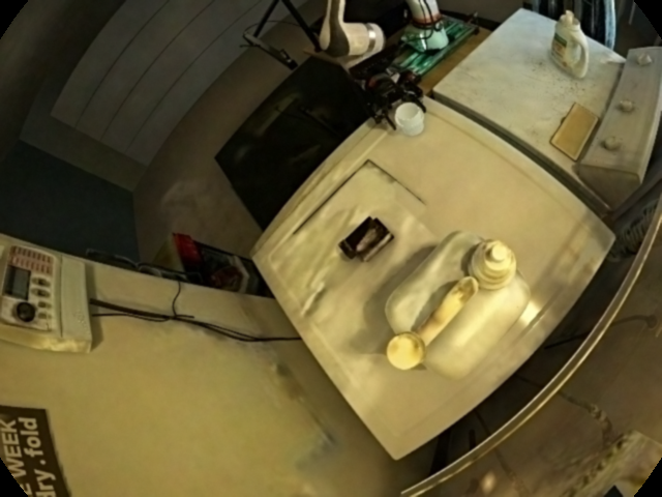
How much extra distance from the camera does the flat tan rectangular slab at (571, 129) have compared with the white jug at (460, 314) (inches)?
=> 7.0 inches
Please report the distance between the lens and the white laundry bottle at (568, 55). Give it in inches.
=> 17.9 inches
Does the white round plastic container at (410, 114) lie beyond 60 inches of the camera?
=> no
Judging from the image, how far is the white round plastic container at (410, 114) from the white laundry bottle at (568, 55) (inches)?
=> 24.9 inches
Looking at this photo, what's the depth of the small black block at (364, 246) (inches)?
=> 22.1 inches
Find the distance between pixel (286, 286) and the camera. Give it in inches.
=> 26.8 inches
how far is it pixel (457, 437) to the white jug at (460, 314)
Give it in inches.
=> 40.8 inches
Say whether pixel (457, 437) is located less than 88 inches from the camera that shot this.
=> yes
